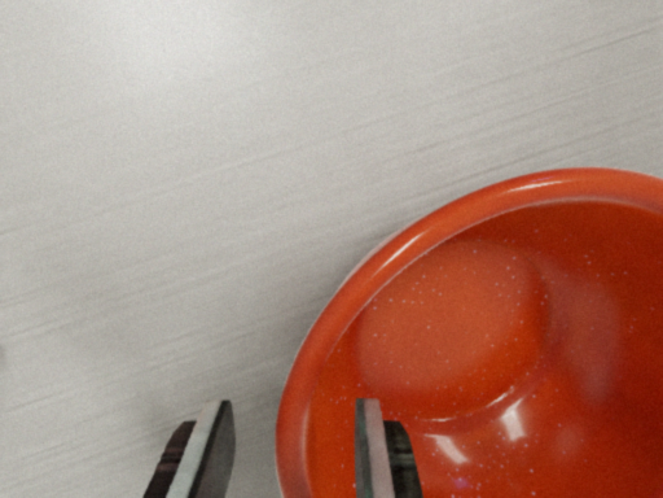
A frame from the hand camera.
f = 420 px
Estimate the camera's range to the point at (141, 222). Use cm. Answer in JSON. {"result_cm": 14.9}
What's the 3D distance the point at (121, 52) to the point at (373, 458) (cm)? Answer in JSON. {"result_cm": 13.6}
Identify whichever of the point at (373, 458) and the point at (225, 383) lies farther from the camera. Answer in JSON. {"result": "point at (225, 383)"}
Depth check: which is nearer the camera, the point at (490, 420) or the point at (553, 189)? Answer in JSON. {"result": "point at (553, 189)"}
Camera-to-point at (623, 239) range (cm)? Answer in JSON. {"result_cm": 14.8}
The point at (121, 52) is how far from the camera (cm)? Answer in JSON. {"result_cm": 13.0}
